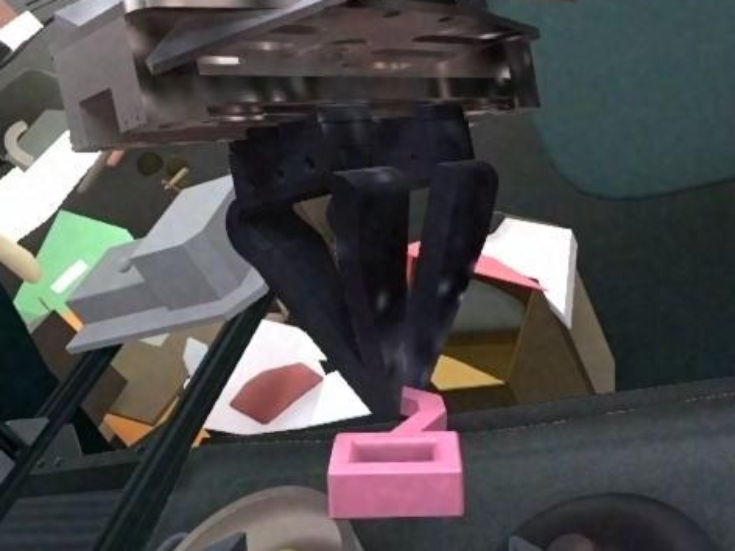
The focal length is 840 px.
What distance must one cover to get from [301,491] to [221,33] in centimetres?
32.8

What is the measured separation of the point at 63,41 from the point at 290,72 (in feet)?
0.273

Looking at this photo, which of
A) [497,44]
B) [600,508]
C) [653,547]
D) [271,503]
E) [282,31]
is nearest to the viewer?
[282,31]

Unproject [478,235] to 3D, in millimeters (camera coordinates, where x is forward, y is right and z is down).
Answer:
(241, 32, -11)

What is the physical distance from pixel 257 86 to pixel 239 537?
99mm

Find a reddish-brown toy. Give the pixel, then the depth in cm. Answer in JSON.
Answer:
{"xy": [263, 393], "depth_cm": 104.3}

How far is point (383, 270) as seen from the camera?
0.214m

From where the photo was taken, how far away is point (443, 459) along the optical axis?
0.188 m

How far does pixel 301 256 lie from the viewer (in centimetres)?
23.3

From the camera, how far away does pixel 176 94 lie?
0.179 m

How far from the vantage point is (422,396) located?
23.5 cm

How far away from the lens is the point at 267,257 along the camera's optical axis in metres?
0.230

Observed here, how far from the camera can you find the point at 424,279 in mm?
238

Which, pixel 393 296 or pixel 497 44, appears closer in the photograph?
pixel 393 296

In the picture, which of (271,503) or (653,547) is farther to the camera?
(271,503)

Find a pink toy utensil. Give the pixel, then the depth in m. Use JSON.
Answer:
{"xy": [432, 472], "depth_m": 0.184}

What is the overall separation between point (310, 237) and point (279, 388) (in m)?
0.819

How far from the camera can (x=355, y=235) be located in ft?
0.668

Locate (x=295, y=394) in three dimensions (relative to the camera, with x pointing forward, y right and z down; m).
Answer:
(1.022, -0.088, 0.144)
